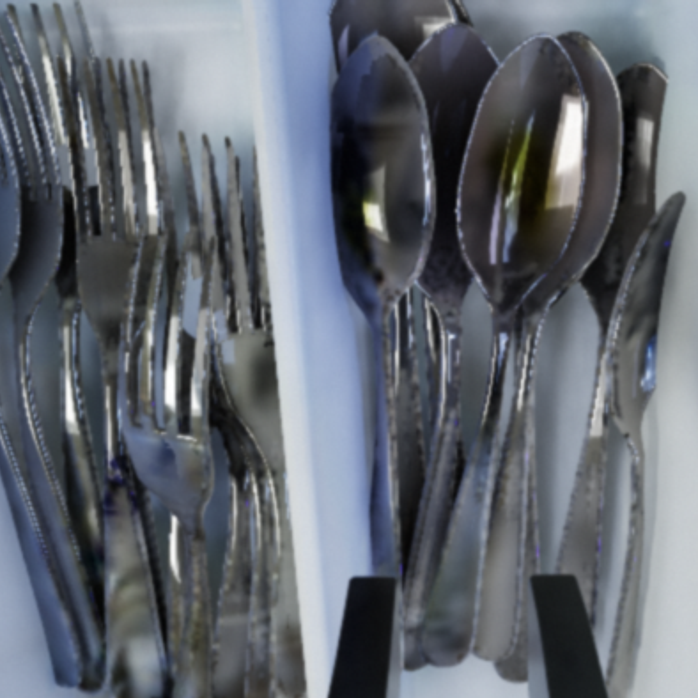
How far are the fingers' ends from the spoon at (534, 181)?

0.104m in a straight line.

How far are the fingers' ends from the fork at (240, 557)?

0.104m in a straight line.

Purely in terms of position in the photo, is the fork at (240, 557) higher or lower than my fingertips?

In the photo, the fork at (240, 557) appears higher than the fingertips.

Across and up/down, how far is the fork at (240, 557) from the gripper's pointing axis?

It's 0.056m left and 0.033m down.

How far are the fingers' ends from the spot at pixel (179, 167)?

0.133m in a straight line.

